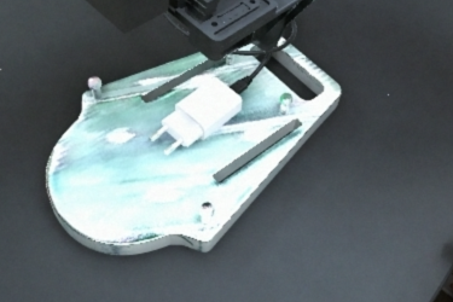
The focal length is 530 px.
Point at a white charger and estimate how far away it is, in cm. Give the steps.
Position in the image: (218, 106)
Edge pixels: (181, 100), (208, 135)
Span in the image = √((208 − 181)² + (135 − 100)²) = 44 px
Physical span ≈ 3.9 cm
Depth = focal length × physical span / span in the image = 530 × 3.9 / 44 = 47.0 cm
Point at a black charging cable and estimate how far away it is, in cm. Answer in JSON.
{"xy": [243, 86], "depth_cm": 51.0}
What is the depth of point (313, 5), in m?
0.646
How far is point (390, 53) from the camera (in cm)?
60.3
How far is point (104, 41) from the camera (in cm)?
57.4
